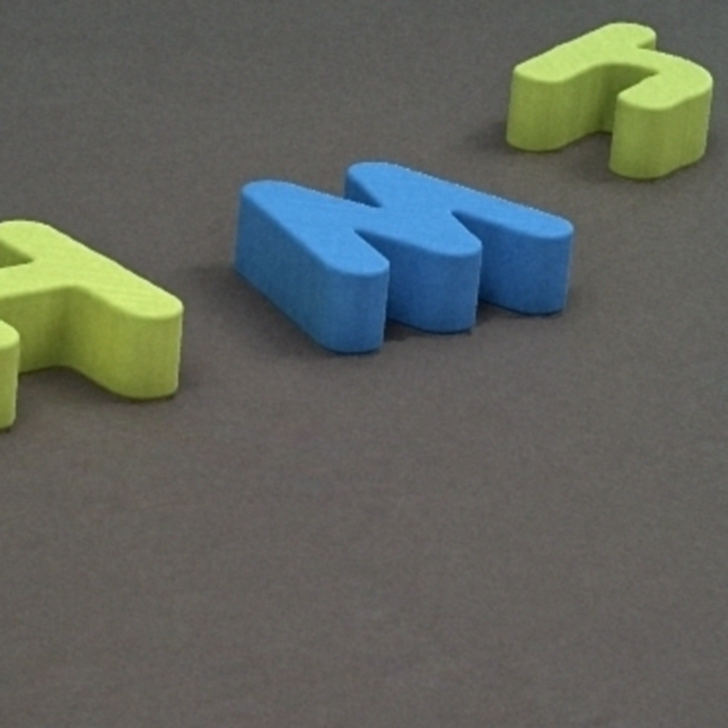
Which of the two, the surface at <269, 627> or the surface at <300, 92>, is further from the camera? surface at <300, 92>
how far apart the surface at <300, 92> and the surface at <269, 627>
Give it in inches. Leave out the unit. 7.0
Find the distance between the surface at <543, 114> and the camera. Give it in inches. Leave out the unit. 23.2
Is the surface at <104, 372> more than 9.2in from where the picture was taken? yes
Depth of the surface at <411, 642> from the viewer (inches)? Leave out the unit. 17.5
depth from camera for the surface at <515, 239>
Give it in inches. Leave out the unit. 20.9
